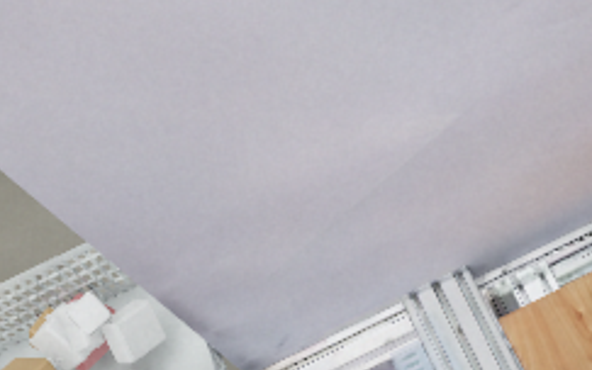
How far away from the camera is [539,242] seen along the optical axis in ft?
4.994

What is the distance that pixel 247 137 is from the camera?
101.3cm

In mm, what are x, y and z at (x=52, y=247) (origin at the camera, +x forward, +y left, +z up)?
(2505, 480, -124)

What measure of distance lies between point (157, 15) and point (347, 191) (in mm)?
391

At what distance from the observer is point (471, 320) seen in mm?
1462

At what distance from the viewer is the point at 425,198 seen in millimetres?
1262

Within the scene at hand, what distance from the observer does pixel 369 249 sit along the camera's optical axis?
4.337 feet

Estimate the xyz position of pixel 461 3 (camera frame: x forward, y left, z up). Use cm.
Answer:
(96.0, -12.9, 14.2)

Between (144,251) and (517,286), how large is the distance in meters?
0.548

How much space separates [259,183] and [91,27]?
0.311 metres

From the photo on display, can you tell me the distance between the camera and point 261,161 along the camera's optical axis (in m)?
1.058

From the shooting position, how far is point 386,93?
1.039 meters

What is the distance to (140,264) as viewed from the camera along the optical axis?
1.137 m

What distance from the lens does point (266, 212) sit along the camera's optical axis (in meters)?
1.148

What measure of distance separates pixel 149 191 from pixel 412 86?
236mm

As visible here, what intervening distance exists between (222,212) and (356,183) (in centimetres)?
13.7

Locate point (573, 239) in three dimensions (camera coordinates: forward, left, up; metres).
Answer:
(1.512, -0.345, -0.068)

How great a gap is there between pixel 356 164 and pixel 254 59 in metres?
0.243
